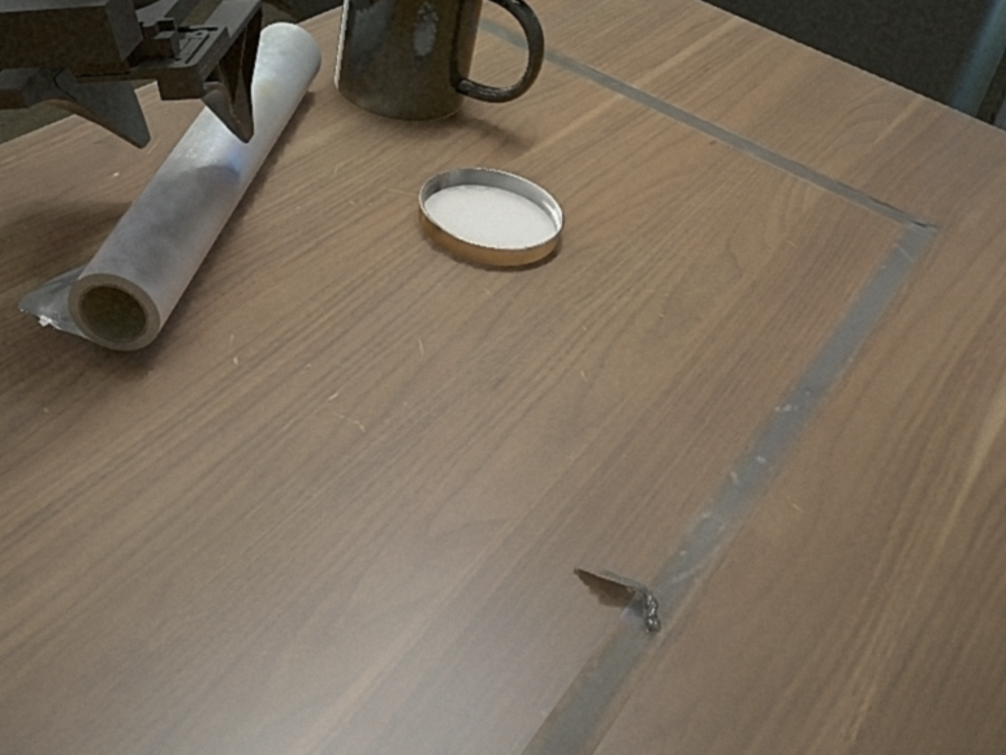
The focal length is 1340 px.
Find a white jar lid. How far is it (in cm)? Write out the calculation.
Position in the image: (505, 234)
Edge pixels: (419, 202), (560, 231)
Size in pixels = sqrt((560 - 419)^2 + (231 - 202)^2) = 144 px
True size: about 8.9 cm
Distance from the camera = focal length * true size / size in pixels = 1340 * 8.9 / 144 = 82.8 cm
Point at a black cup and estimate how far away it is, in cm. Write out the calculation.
Position in the image: (417, 73)
Edge pixels: (342, 13), (543, 38)
Size in pixels = sqrt((543 - 342)^2 + (38 - 13)^2) = 203 px
True size: about 13.4 cm
Distance from the camera = focal length * true size / size in pixels = 1340 * 13.4 / 203 = 88.5 cm
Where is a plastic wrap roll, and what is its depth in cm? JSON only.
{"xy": [108, 302], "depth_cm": 66.8}
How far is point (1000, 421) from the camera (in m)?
0.771
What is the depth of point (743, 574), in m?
0.627
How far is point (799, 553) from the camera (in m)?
0.647
